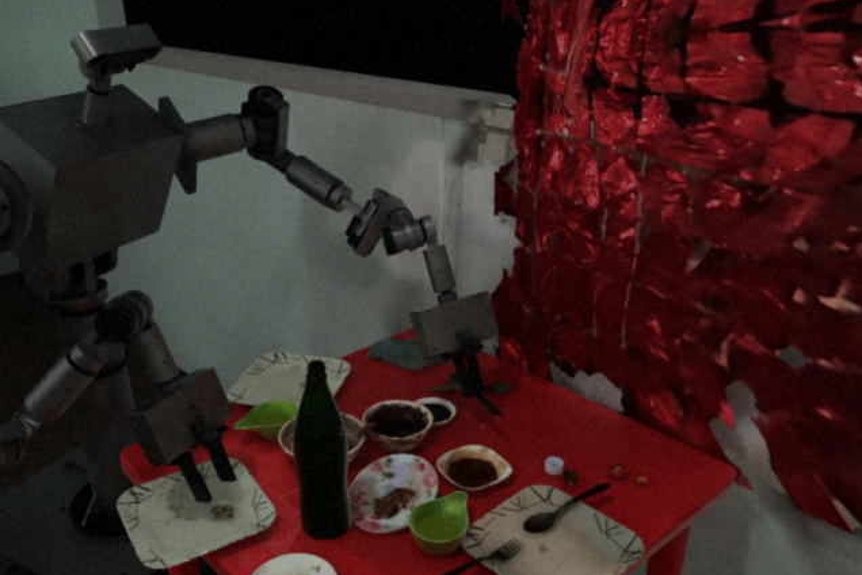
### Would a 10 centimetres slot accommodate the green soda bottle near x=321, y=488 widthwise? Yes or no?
yes

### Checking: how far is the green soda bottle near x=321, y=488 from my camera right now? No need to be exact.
approx. 109 centimetres

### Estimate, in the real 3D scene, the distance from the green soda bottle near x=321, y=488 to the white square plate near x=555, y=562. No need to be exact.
approx. 35 centimetres

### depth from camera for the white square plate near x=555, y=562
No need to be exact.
approx. 109 centimetres

